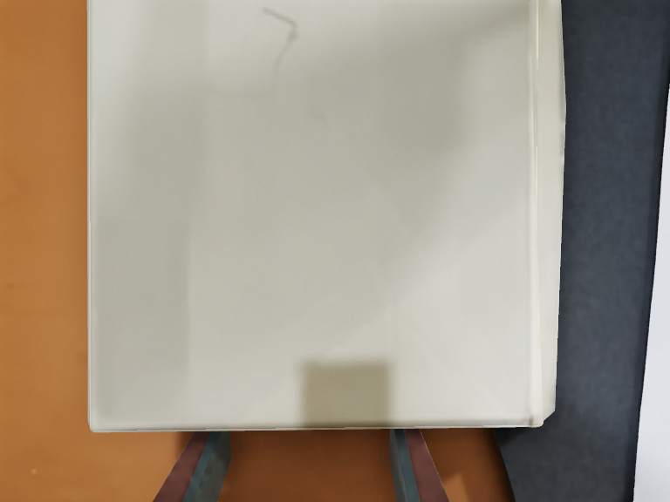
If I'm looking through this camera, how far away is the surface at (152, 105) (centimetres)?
14.6
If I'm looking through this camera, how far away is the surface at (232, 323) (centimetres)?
14.8
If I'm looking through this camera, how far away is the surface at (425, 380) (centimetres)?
15.4
